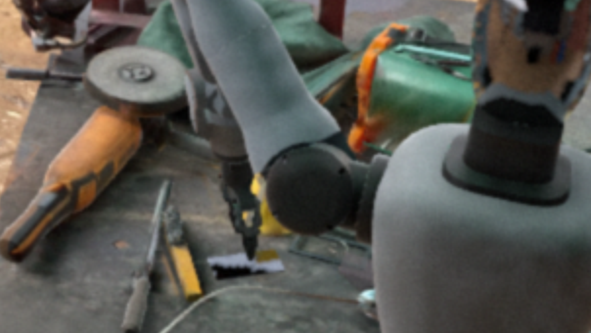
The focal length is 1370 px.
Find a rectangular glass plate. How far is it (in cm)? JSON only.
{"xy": [267, 265], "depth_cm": 209.3}
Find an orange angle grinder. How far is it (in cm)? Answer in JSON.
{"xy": [120, 132], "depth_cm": 222.0}
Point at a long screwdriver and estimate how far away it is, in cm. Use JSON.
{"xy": [134, 304], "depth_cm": 196.3}
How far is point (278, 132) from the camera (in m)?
1.53
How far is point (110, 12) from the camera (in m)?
2.51
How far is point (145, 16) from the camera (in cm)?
251.0
